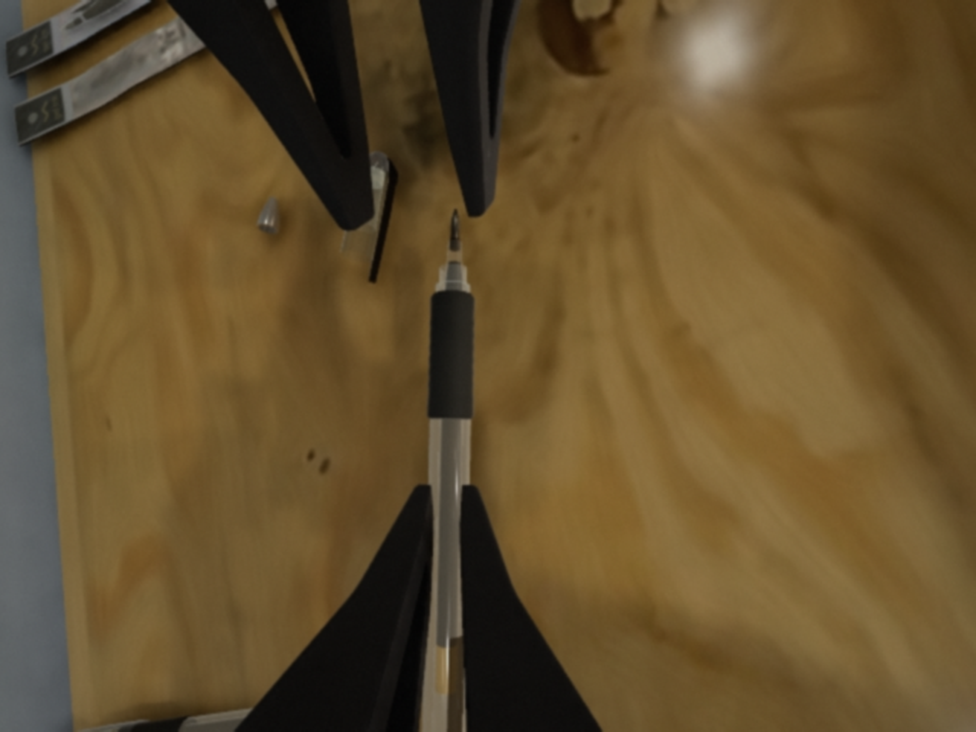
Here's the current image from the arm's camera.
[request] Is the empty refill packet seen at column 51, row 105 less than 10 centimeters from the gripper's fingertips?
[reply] No.
